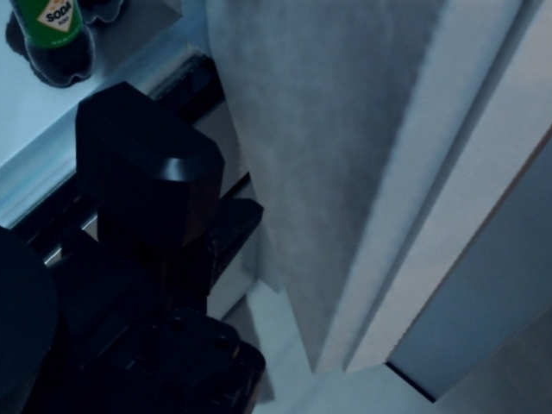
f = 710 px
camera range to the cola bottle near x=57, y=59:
27.7 in.
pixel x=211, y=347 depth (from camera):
10.1 in.
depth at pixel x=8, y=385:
7.1 in.
